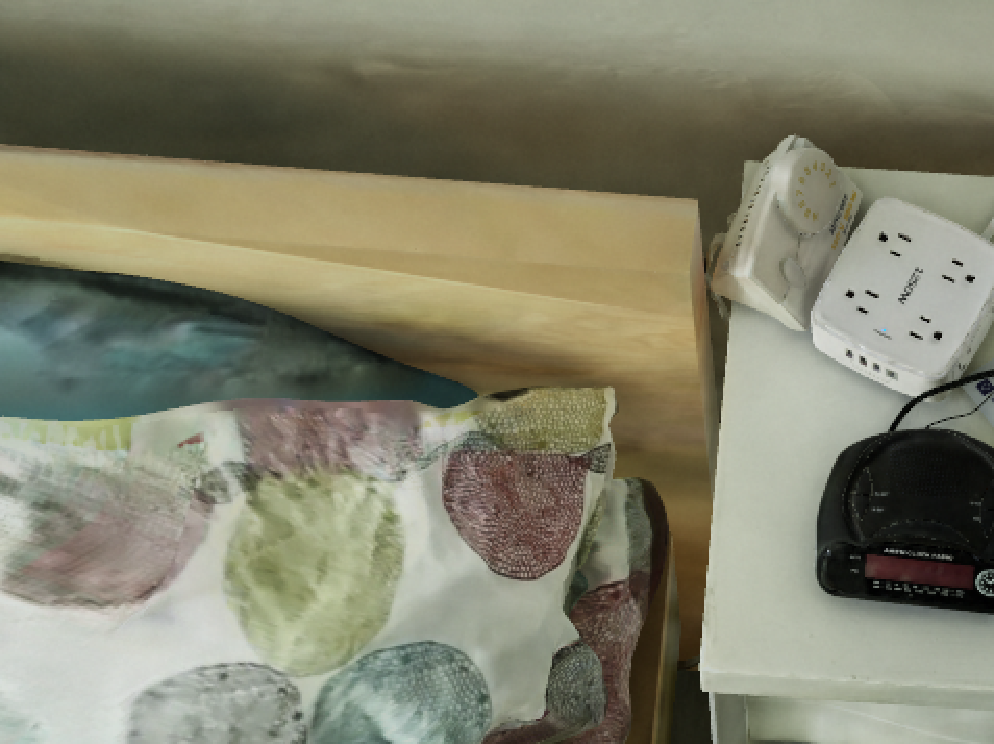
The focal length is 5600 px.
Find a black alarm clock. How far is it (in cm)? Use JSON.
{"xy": [965, 494], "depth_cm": 350.9}
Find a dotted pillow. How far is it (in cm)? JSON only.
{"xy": [357, 642], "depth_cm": 355.9}
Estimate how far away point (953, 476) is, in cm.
351.6
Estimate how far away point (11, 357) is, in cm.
363.0
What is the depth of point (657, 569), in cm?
372.7
